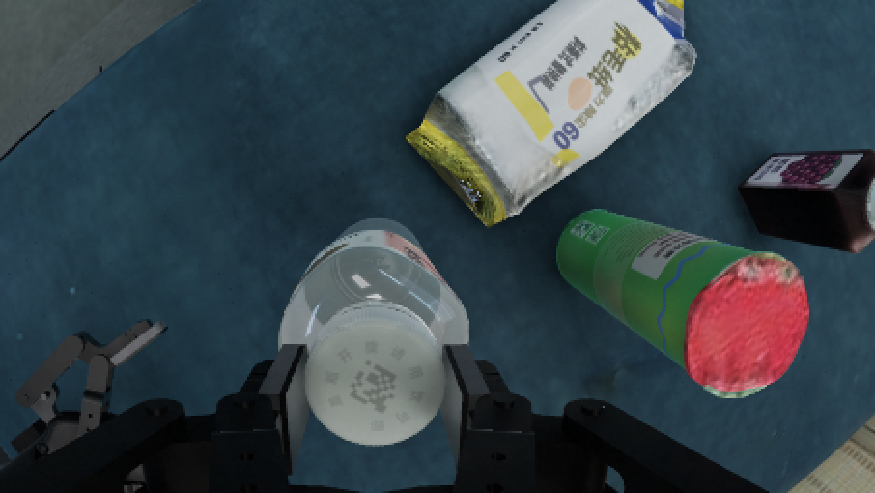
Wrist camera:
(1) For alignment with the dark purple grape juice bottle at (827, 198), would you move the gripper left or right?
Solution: right
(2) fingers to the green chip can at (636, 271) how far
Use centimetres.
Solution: 17.7
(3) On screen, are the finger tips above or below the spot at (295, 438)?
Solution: above
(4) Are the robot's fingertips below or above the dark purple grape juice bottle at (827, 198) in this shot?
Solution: below
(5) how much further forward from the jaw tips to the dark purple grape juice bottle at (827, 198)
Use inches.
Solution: 5.0
